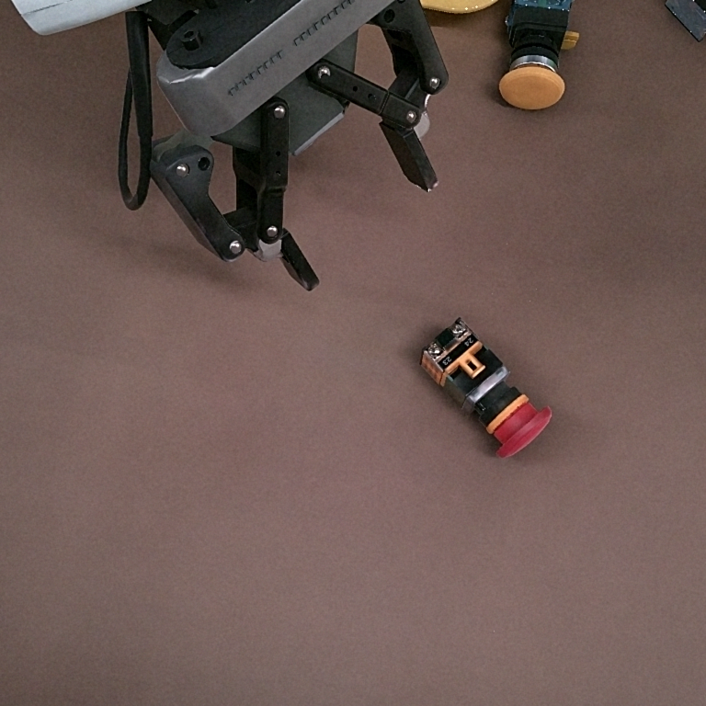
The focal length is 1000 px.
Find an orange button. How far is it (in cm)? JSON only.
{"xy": [540, 56], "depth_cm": 59.9}
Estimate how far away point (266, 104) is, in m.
0.43
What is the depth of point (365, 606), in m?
0.55
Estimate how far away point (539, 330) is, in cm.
59.1
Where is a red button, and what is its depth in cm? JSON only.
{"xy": [459, 370], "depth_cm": 55.3}
